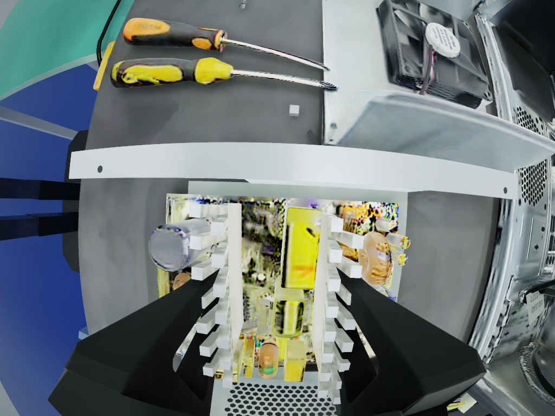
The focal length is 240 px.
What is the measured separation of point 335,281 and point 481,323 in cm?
16.7

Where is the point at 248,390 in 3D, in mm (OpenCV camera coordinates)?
(-20, 124, 130)

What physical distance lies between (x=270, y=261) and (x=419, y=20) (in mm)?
196

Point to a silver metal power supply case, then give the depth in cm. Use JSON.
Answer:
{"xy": [359, 171], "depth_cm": 5.3}

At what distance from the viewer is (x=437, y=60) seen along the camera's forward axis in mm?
116

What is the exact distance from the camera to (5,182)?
11.23 inches

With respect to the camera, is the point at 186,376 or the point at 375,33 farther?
the point at 375,33

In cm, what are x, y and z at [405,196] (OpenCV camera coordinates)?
(8.2, -0.7, 14.0)

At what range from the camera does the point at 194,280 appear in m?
0.08

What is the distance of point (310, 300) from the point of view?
0.437 ft

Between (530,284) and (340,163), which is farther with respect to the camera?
(530,284)

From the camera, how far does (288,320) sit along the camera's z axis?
95 mm

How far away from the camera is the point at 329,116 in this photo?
132 millimetres

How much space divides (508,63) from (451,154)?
0.17m

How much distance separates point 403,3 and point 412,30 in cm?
2.7

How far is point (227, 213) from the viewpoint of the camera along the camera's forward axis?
3.83 inches

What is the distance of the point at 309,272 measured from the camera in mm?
90

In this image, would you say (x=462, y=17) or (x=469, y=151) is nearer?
(x=469, y=151)
